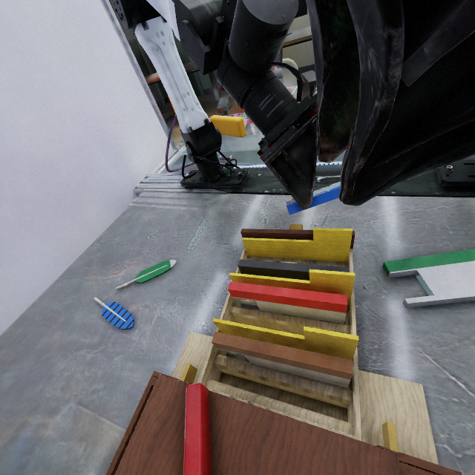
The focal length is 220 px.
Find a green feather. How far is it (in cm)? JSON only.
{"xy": [153, 272], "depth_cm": 45.9}
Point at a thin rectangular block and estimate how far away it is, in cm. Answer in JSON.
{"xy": [309, 366], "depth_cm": 21.2}
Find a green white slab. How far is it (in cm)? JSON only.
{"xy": [455, 281], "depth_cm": 28.9}
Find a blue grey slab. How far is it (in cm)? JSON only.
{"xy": [332, 191], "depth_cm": 27.5}
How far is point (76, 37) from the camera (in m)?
0.58
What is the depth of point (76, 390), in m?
0.34
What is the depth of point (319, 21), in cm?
9.4
